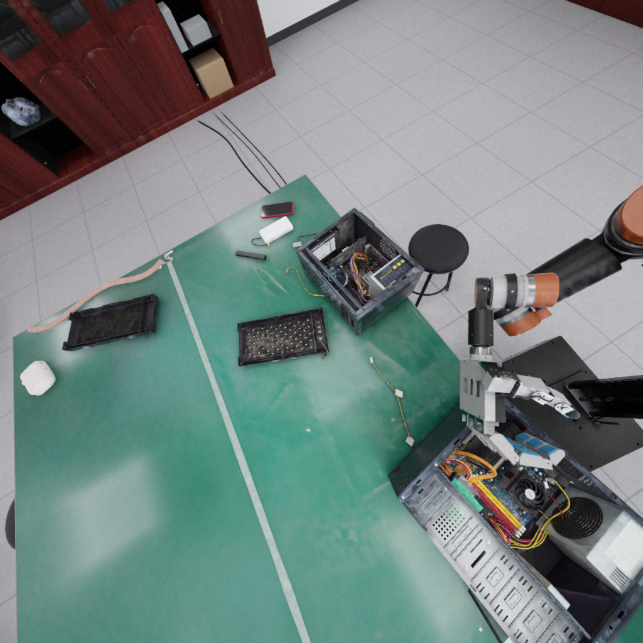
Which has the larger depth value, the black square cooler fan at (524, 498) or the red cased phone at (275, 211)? the red cased phone
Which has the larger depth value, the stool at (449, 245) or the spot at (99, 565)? the stool at (449, 245)
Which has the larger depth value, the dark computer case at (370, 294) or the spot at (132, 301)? the spot at (132, 301)
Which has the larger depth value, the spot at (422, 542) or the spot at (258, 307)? the spot at (258, 307)
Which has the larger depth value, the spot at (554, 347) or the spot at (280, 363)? the spot at (554, 347)
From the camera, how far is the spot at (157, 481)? 81.8 centimetres
